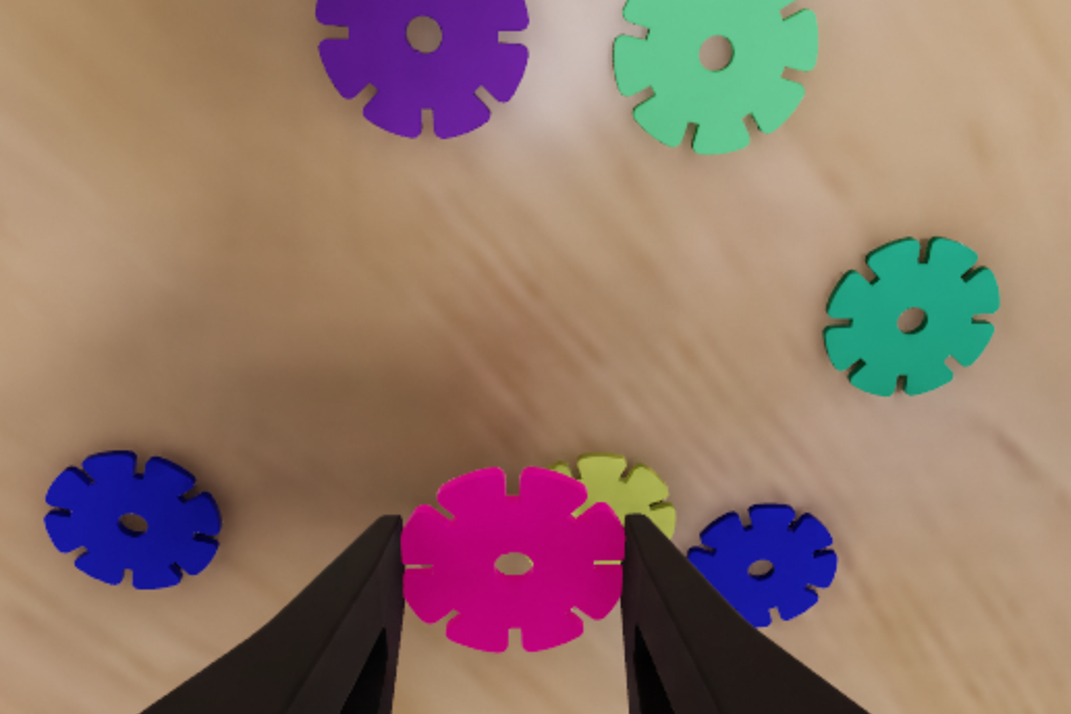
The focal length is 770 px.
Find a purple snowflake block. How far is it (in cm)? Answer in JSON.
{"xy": [472, 25], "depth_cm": 12.0}
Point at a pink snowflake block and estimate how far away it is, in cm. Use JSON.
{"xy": [557, 578], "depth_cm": 11.1}
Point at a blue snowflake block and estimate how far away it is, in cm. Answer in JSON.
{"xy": [162, 492], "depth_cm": 15.0}
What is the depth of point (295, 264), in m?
0.136
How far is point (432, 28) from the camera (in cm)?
12.3
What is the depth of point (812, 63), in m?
0.125
